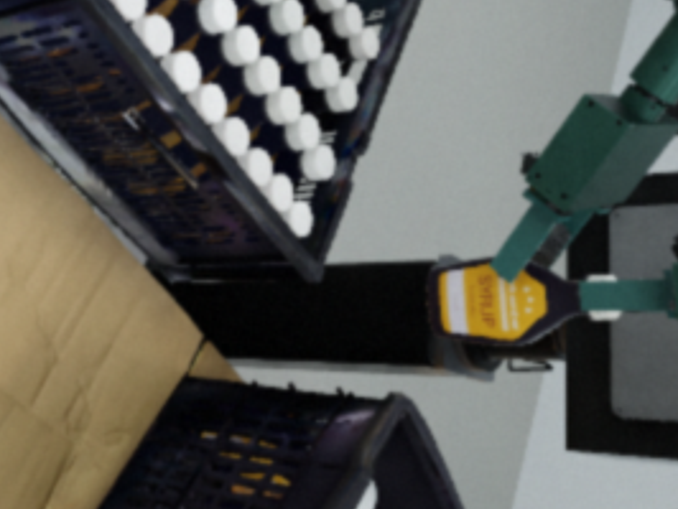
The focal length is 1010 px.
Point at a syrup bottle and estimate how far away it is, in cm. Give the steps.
Pixel: (483, 319)
Edge pixels: (428, 301), (580, 301)
Apparent size = 580 - 428 = 152 px
Actual size: about 13.9 cm
Depth = focal length * actual size / apparent size = 1010 * 13.9 / 152 = 92.4 cm
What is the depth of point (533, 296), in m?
0.88
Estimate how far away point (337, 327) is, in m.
1.41
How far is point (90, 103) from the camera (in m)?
0.92
